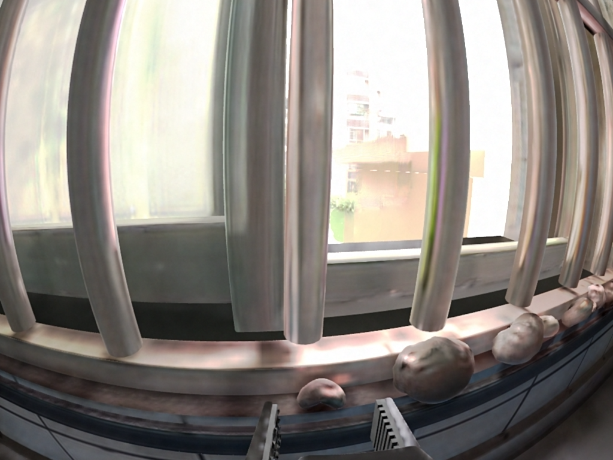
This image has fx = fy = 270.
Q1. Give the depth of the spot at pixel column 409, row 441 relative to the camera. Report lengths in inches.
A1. ~3 inches

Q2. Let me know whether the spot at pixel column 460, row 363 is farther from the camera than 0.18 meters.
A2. no

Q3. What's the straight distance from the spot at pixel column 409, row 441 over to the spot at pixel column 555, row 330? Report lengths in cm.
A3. ~18 centimeters

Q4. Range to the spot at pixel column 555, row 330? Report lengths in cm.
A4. ~15 centimeters

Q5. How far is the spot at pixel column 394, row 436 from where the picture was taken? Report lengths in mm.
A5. ~76 millimeters

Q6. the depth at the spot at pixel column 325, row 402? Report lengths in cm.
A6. ~13 centimeters

